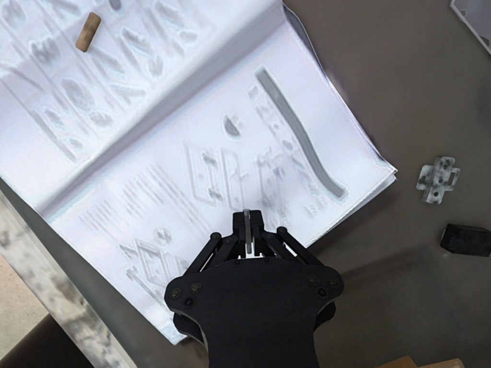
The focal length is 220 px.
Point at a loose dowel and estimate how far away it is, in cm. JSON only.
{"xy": [93, 26], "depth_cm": 17.3}
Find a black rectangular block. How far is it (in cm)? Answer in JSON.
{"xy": [466, 241], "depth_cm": 22.7}
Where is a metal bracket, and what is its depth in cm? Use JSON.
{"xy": [438, 173], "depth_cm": 22.0}
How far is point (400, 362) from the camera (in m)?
0.276
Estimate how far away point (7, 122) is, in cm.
19.2
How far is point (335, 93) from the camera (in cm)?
19.9
